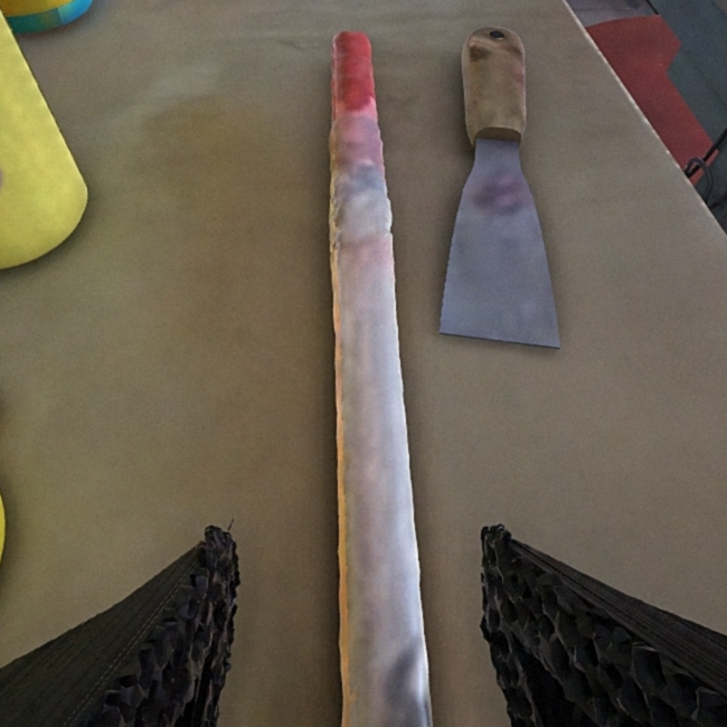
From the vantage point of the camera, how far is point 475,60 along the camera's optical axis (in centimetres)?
24.4

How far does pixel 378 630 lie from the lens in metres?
0.119

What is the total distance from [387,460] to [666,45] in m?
1.045

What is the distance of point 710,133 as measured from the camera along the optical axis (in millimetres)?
397

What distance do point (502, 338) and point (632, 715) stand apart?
0.132 meters

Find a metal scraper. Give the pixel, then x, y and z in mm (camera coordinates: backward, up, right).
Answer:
(503,239), at (-200, 46, 50)

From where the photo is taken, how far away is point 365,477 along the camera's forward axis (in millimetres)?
137

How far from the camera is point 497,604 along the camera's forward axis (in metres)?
0.093

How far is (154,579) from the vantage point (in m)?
0.071

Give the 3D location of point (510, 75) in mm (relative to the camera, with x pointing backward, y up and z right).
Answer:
(-237, 128, 63)

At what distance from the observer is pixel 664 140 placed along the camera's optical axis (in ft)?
2.473

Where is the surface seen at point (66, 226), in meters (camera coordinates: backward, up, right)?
(-0.185, 0.051, -0.112)

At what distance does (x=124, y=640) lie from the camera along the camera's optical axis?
5.3cm
